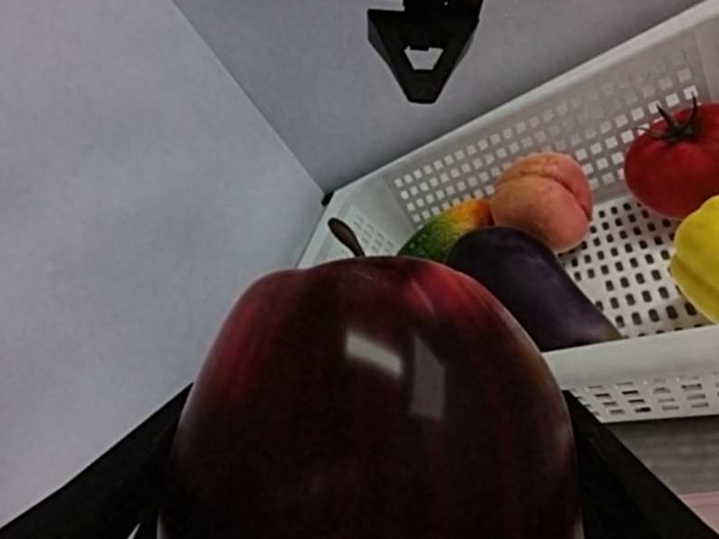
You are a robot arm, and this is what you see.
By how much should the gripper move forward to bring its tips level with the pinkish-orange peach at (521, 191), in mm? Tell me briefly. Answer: About 216 millimeters.
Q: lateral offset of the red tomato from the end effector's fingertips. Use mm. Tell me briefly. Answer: Estimate: 182 millimeters right.
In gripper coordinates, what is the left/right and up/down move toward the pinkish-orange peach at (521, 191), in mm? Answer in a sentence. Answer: Go 96 millimeters right and 45 millimeters down.
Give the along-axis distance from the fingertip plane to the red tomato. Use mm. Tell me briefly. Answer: Roughly 192 millimeters ahead of the tips.
